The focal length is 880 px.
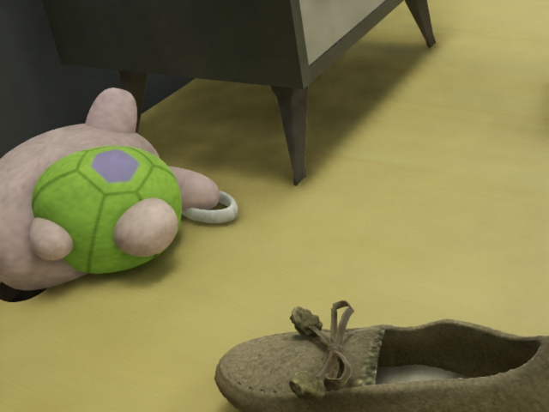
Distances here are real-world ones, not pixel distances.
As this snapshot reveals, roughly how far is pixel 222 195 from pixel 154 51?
167 millimetres

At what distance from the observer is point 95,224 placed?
0.79 metres

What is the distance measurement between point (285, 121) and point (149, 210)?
187 mm

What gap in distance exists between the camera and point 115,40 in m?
0.93

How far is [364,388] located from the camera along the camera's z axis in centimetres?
55.6

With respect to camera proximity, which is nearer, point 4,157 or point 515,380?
point 515,380

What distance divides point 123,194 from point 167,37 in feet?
0.63

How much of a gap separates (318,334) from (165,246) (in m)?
0.24

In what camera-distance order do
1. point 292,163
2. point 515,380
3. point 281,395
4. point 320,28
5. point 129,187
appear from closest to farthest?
point 515,380
point 281,395
point 129,187
point 320,28
point 292,163

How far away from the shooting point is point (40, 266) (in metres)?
0.81

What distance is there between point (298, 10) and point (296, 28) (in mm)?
17

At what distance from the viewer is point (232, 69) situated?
871mm

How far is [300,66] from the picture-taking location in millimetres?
827

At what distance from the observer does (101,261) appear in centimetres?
80.9

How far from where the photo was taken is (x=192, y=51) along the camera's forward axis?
0.89m

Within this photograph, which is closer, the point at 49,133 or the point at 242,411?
the point at 242,411

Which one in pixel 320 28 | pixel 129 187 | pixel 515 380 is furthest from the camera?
pixel 320 28

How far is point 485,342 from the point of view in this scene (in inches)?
23.07

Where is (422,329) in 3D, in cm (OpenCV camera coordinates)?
(9.9, 8.2, 58.9)

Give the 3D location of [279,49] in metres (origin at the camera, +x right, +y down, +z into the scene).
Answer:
(0.004, -0.147, 0.828)

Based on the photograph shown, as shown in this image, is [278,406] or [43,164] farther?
[43,164]

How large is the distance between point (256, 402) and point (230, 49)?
39.1 centimetres

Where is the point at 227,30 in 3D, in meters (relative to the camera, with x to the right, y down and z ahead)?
(-0.045, -0.169, 0.848)
